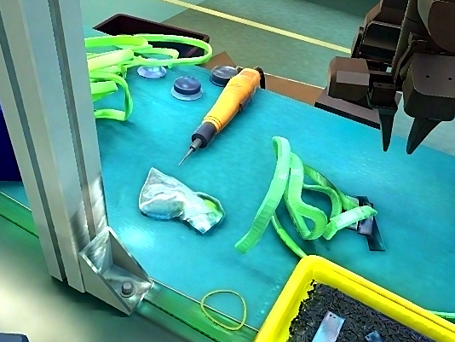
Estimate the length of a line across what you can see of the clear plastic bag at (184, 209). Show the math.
True size ≈ 10.8 cm
Opposite edges: (142, 188), (217, 226)
Size in the image = √((217 - 142)² + (226 - 188)²) = 84 px
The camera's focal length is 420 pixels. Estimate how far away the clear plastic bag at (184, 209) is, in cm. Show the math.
Distance from the camera = focal length · true size / size in the image = 420 · 10.8 / 84 = 54.0 cm
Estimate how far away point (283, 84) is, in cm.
150.2
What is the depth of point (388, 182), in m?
0.616
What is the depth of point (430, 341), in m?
0.413
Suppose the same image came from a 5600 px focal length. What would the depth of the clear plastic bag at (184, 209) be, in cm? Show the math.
Distance from the camera = focal length · true size / size in the image = 5600 · 10.8 / 84 = 720.0 cm
